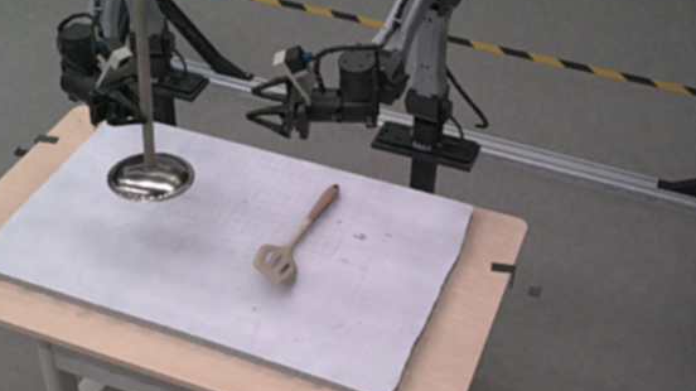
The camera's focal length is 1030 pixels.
Query: What's the z-distance of the slotted spatula at (272, 275) from the camera?
Result: approximately 175 cm
Query: what is distance of the surface at (275, 377) to the camera
Result: approximately 165 cm
Query: How far does the camera sit from the utensil stand at (148, 184)?
Result: approximately 174 cm
Query: Distance of the surface at (469, 145) from the lens?
Result: approximately 208 cm
